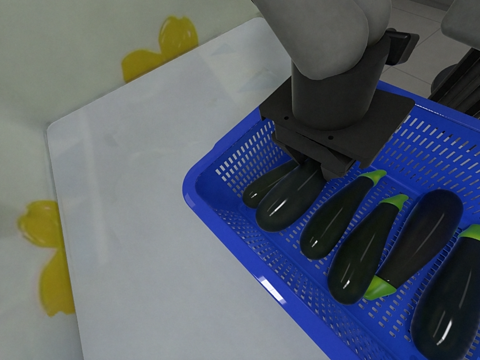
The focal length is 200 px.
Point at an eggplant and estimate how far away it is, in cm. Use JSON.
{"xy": [286, 213], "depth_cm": 20.7}
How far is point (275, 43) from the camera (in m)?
0.50
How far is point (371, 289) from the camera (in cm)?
23.3
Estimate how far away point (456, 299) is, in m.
0.20
